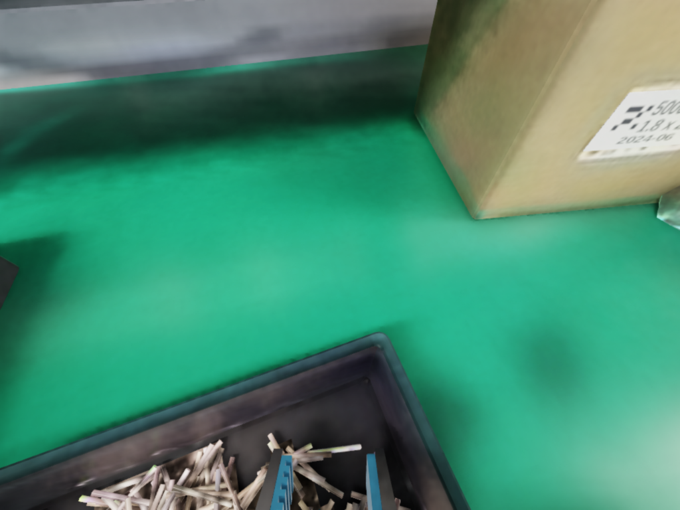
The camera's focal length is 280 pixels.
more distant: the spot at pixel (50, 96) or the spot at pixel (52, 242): the spot at pixel (50, 96)
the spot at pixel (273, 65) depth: 39.4 centimetres
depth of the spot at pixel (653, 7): 11.5 centimetres
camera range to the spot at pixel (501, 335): 16.2 centimetres
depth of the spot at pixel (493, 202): 20.1 centimetres
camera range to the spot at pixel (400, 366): 11.2 centimetres
